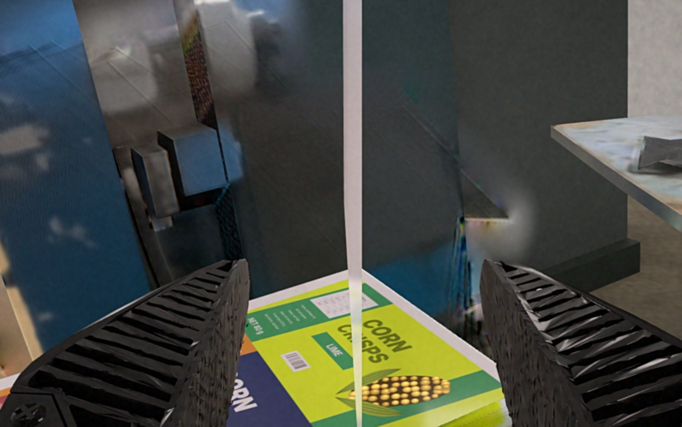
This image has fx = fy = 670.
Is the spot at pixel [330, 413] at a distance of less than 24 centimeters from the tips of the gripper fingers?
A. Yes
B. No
B

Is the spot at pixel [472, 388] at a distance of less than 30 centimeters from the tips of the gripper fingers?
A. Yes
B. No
B

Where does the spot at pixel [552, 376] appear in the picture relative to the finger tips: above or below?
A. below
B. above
A

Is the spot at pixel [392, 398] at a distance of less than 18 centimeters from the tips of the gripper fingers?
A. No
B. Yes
A

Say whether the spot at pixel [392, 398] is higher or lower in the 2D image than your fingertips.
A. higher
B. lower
B

